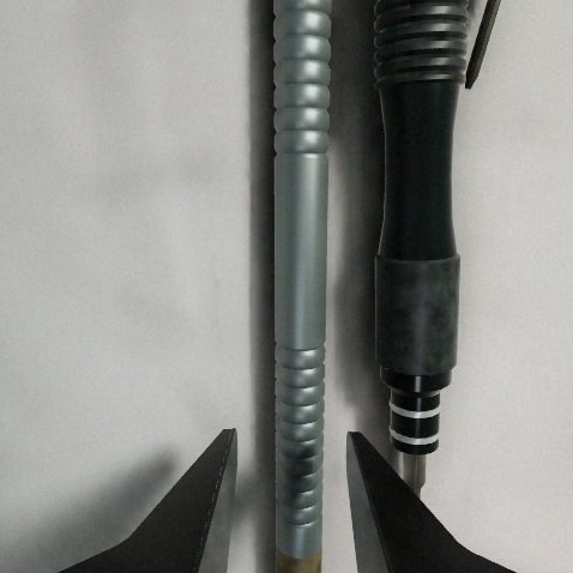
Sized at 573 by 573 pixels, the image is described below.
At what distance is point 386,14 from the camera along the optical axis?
66 millimetres

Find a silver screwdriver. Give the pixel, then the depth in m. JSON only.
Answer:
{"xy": [306, 133], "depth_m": 0.072}

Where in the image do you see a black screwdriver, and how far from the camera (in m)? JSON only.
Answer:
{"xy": [424, 317], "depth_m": 0.074}

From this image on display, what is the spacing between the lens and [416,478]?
85 millimetres

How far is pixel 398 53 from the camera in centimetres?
6.6

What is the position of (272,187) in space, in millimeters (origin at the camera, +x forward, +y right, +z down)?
(82, -2, -16)

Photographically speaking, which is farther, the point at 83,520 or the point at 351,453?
the point at 83,520

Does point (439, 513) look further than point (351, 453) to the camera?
Yes

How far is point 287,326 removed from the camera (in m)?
0.079

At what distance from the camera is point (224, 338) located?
3.43 inches

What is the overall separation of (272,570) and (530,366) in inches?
2.36

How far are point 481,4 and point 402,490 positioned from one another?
0.226 feet

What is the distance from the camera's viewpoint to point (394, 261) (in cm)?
7.3

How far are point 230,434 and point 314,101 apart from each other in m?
0.048

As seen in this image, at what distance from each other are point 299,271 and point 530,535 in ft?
0.218

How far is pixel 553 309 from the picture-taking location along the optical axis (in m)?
0.086

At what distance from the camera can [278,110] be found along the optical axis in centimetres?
7.4

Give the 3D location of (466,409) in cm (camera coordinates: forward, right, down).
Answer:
(9.0, 3.2, 2.1)
